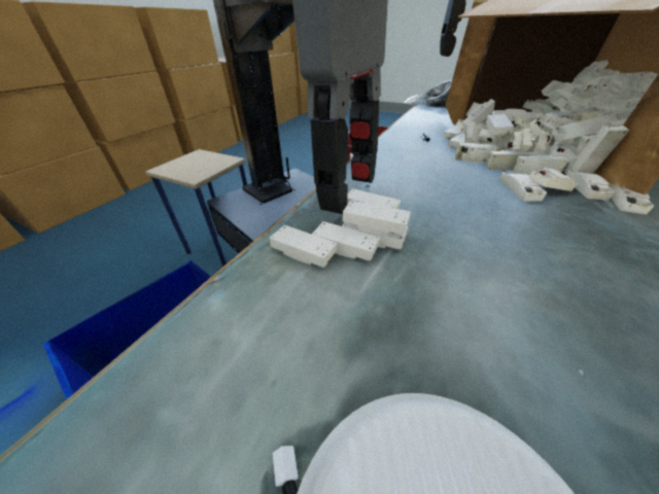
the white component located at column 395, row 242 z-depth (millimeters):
380
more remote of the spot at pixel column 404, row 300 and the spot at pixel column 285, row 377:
spot at pixel column 404, row 300
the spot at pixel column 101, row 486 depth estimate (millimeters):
194
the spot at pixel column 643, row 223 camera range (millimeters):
438
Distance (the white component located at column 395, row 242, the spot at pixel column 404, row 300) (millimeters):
91
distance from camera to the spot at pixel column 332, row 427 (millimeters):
221
